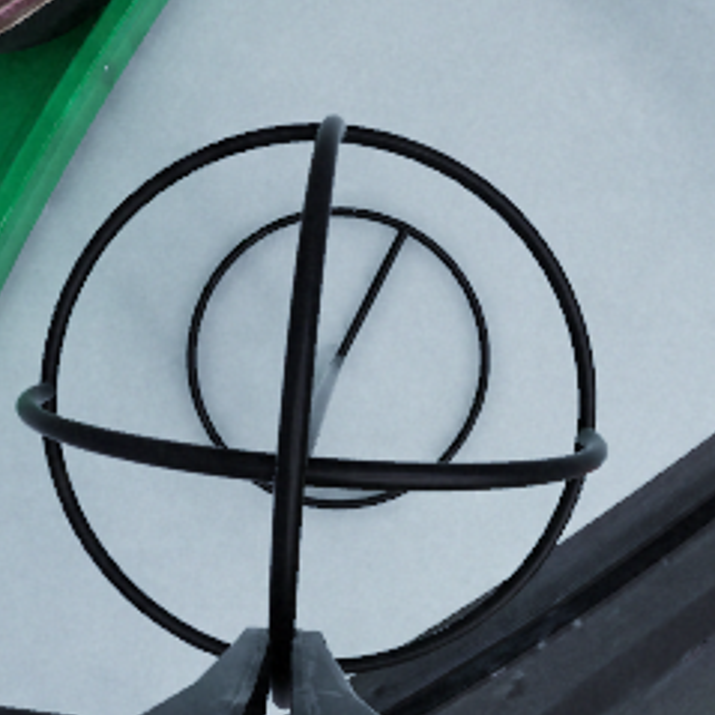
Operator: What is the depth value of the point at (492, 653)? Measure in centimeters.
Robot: 39.5 cm
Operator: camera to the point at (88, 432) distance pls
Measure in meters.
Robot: 0.132 m
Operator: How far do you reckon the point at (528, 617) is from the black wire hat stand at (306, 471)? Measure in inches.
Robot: 12.6 in
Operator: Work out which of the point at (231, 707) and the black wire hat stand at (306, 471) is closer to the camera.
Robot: the point at (231, 707)
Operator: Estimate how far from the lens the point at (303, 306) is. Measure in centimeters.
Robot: 12.2 cm
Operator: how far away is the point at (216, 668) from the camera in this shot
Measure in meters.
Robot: 0.105 m
